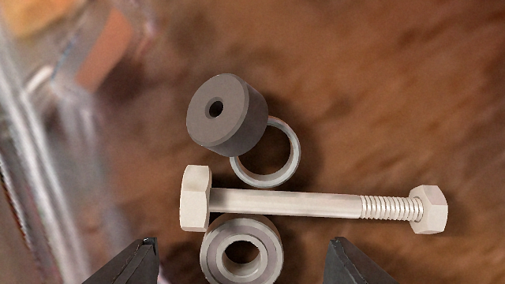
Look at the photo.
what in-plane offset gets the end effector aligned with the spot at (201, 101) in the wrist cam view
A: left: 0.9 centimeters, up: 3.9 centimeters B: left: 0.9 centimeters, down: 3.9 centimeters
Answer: A: left: 0.9 centimeters, up: 3.9 centimeters
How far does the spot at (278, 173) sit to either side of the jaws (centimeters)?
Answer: right: 0.9 centimeters
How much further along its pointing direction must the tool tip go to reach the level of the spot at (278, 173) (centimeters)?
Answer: 1.0 centimeters
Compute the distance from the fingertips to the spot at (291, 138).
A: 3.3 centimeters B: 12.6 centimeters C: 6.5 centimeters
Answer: A: 3.3 centimeters
